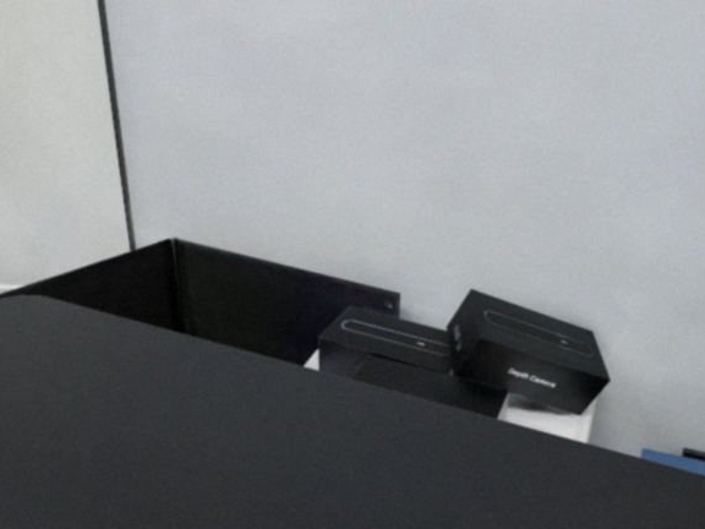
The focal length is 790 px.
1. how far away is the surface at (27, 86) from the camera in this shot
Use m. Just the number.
1.47
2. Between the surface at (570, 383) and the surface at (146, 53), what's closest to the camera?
surface at (570, 383)
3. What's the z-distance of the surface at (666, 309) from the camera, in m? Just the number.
1.08
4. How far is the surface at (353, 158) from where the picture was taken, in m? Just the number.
1.21
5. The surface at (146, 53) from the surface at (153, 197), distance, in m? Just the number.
0.26
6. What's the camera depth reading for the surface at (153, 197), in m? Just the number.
1.44
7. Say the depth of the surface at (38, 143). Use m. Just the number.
1.52
